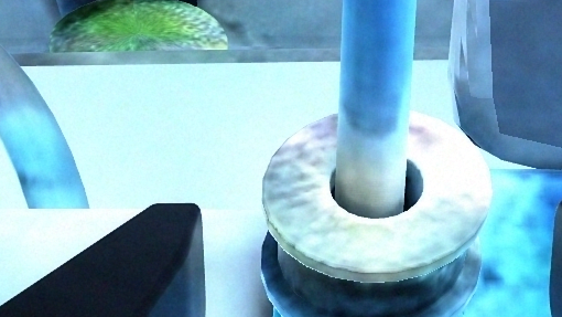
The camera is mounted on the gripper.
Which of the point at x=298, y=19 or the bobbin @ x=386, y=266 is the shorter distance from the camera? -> Looks like the bobbin @ x=386, y=266.
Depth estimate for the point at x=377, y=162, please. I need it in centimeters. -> Approximately 12.3 cm.
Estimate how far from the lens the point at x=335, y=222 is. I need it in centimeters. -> About 12.3 cm.
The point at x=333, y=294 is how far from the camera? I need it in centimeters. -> Somewhere near 12.4 cm.
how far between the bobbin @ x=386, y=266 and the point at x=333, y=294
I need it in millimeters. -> Close to 8 mm.
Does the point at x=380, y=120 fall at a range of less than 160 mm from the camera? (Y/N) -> Y
